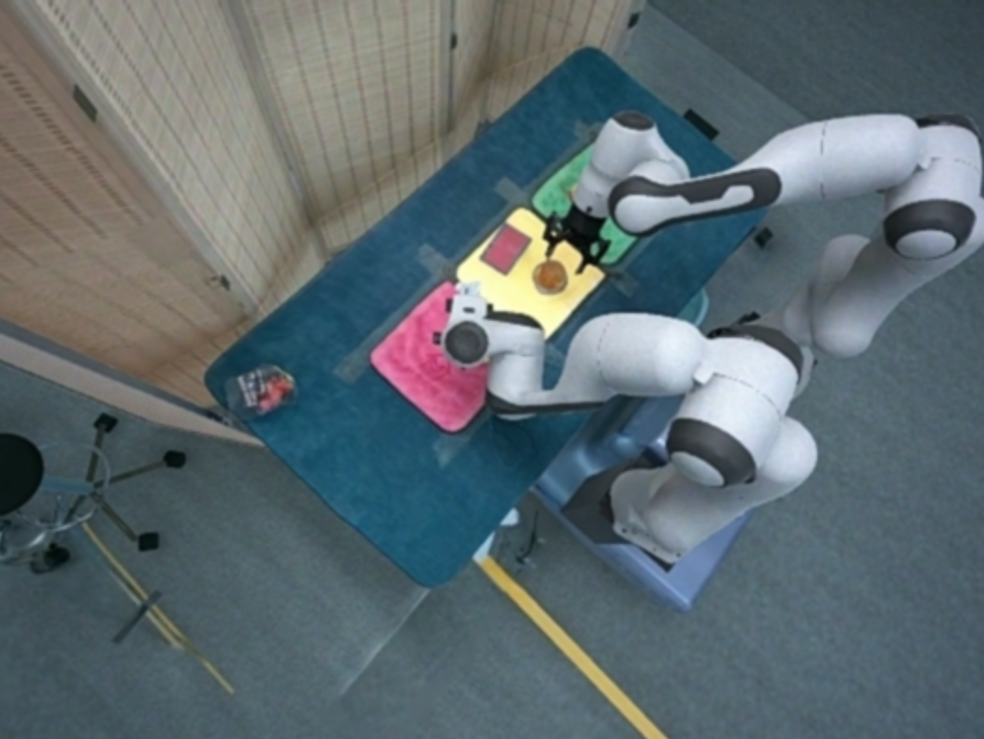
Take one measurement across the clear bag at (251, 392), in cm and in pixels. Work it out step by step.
True span ≈ 13.6 cm
Opposite edges: (229, 401), (292, 377)
Span in the image = sqrt((292 - 229)^2 + (401 - 377)^2) = 67 px
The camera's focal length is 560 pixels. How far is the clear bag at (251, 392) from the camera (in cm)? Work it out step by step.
Distance = focal length * true span / span in the image = 560 * 13.6 / 67 = 113.7 cm
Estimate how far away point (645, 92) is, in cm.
163.0
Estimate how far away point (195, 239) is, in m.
1.07
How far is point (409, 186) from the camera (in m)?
1.97
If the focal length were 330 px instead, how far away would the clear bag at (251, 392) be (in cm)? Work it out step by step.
Distance = focal length * true span / span in the image = 330 * 13.6 / 67 = 67.0 cm
